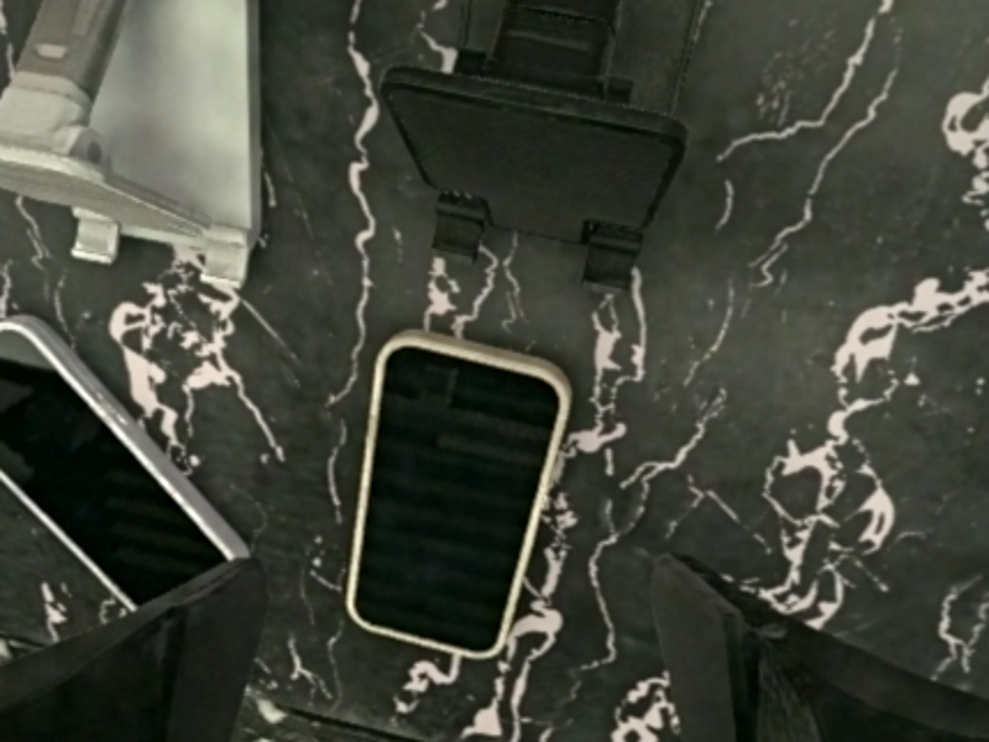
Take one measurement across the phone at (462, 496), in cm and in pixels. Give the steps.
Physical size ≈ 7.5 cm
Edges: (364, 473), (539, 515)
Apparent size = √((539 - 364)² + (515 - 473)²) = 180 px
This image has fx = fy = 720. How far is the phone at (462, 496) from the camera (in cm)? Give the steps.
Depth = focal length · physical size / apparent size = 720 · 7.5 / 180 = 30.0 cm
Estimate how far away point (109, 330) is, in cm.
30.5
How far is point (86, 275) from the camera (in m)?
0.295
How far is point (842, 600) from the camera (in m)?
0.304
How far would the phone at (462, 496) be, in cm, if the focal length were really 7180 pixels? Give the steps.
Depth = focal length · physical size / apparent size = 7180 · 7.5 / 180 = 299.2 cm
